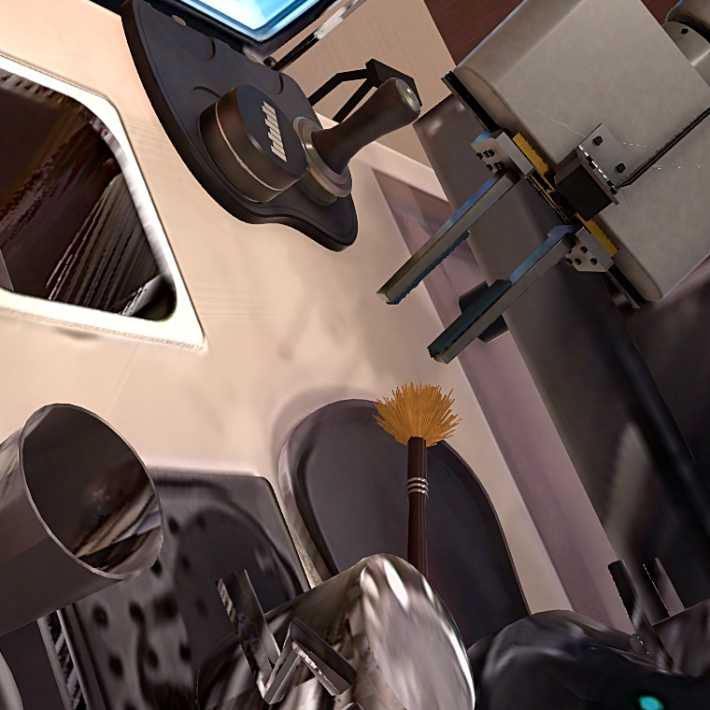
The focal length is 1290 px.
Prompt: Please tell me the depth of the tamper located at [330, 176] as seen from the camera.
Response: 84.0 cm.

Prompt: Would you say the spot at [343, 202] is behind the brush located at [417, 426], depth-wise, from the camera's view? (yes/no)
Response: Yes.

Prompt: What is the depth value of the spot at [646, 80]?
Response: 64.6 cm.

Prompt: Figure out the depth difference between the spot at [599, 274] and the closer spot at [193, 536]
Response: 32.5 cm.

Prompt: camera to the spot at [640, 52] longer than camera to the spot at [224, 198]? (yes/no)
Response: No.

Prompt: Can you tell how far the spot at [181, 85] is from the camera?
Response: 77.0 cm.

Prompt: How far is it from the spot at [224, 198] over to the brush located at [417, 426]?
Response: 17.3 cm.

